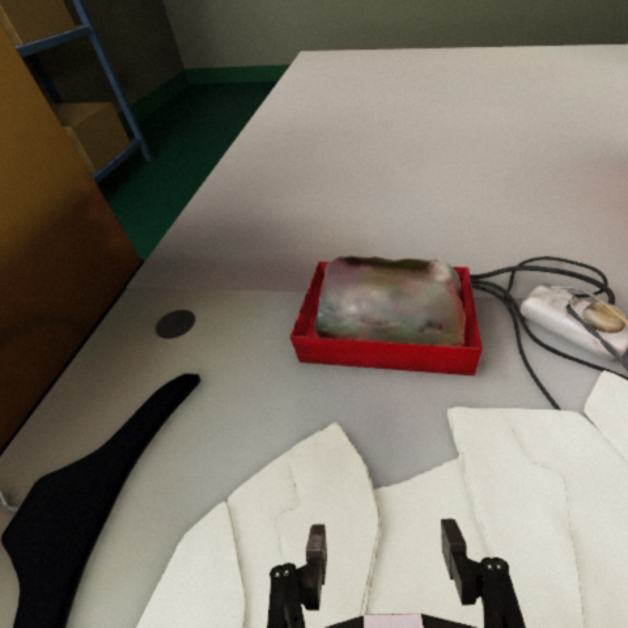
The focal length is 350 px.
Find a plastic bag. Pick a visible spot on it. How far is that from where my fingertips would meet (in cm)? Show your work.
Where the fingertips would meet: pixel (383, 540), depth ≈ 17.6 cm
Plastic bag: pixel (347, 308), depth ≈ 39.8 cm
Ahead = object depth - fingertip depth = 39.8 - 17.6 = 22.2 cm
Right of the fingertips ≈ -1.6 cm
Down from the fingertips ≈ -12.0 cm
Total distance = √(ahead² + right² + down²) = √(22.2² + (-1.6)² + (-12.0)²) = 25.3 cm
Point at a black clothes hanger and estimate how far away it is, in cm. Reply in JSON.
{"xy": [47, 546], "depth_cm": 30.1}
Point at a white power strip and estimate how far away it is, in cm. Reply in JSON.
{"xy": [531, 306], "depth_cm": 44.6}
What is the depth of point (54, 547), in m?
0.300
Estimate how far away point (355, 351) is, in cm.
40.5
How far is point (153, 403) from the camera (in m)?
0.391
